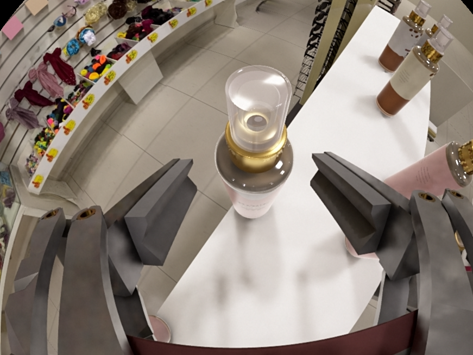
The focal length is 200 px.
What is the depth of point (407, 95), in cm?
18.0
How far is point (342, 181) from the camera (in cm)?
7.1
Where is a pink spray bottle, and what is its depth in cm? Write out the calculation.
Location: (255, 181)
Opposite edges: (216, 167), (290, 172)
Apparent size = sqrt((290 - 216)^2 + (172 - 167)^2) = 74 px
Physical size ≈ 3.7 cm
Depth = focal length * physical size / apparent size = 200 * 3.7 / 74 = 10.0 cm
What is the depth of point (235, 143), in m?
0.079
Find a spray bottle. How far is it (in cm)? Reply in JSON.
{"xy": [410, 86], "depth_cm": 16.5}
